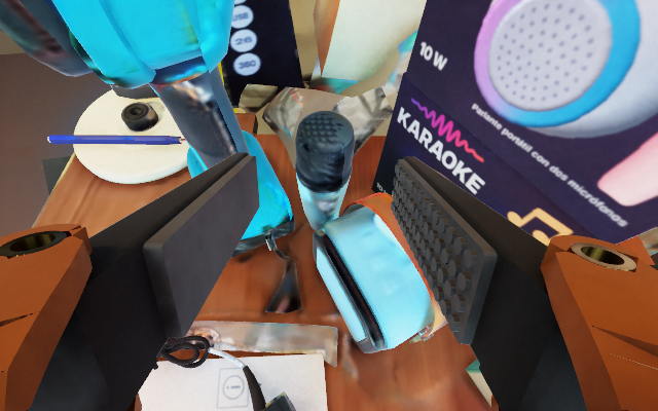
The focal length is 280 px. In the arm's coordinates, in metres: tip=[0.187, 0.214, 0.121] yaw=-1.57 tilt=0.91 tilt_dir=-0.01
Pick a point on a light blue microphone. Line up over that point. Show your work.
Light blue microphone: pixel (318, 193)
Where the gripper would land: (323, 255)
Gap right in the image ≈ -0.005 m
Gap up in the image ≈ 0.039 m
Image right, in the arm's axes = (cos(yaw), sin(yaw)) = (cos(-1.57), sin(-1.57)) = (0.001, -1.000)
Image up, in the arm's axes = (-sin(yaw), cos(yaw)) = (1.000, 0.001)
Move = gap right * image right + gap up * image up = -0.005 * (0.001, -1.000) + 0.039 * (1.000, 0.001) = (0.039, 0.005) m
Target = tip + move = (0.187, 0.214) + (0.039, 0.005) = (0.226, 0.219) m
Distance to move = sqrt(0.039^2 + 0.005^2) = 0.039 m
Lined up already (within 0.02 m)? 0.039 >= 0.02, so no
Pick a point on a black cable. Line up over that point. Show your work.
Black cable: pixel (249, 374)
Where the gripper would land: (323, 255)
Gap right in the image ≈ -0.050 m
Gap up in the image ≈ -0.069 m
Image right, in the arm's axes = (cos(yaw), sin(yaw)) = (cos(-1.57), sin(-1.57)) = (0.001, -1.000)
Image up, in the arm's axes = (-sin(yaw), cos(yaw)) = (1.000, 0.001)
Move = gap right * image right + gap up * image up = -0.050 * (0.001, -1.000) + (-0.069) * (1.000, 0.001) = (-0.069, 0.050) m
Target = tip + move = (0.187, 0.214) + (-0.069, 0.050) = (0.118, 0.264) m
Distance to move = sqrt((-0.069)^2 + 0.050^2) = 0.085 m
Lined up already (within 0.02 m)? 0.085 >= 0.02, so no
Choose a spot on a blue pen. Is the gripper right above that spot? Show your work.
Blue pen: pixel (108, 139)
Where the gripper would land: (323, 255)
Gap right in the image ≈ -0.221 m
Gap up in the image ≈ 0.134 m
Image right, in the arm's axes = (cos(yaw), sin(yaw)) = (cos(-1.57), sin(-1.57)) = (0.001, -1.000)
Image up, in the arm's axes = (-sin(yaw), cos(yaw)) = (1.000, 0.001)
Move = gap right * image right + gap up * image up = -0.221 * (0.001, -1.000) + 0.134 * (1.000, 0.001) = (0.134, 0.221) m
Target = tip + move = (0.187, 0.214) + (0.134, 0.221) = (0.321, 0.435) m
Distance to move = sqrt(0.134^2 + 0.221^2) = 0.258 m
Lined up (within 0.02 m)? 0.258 >= 0.02, so no
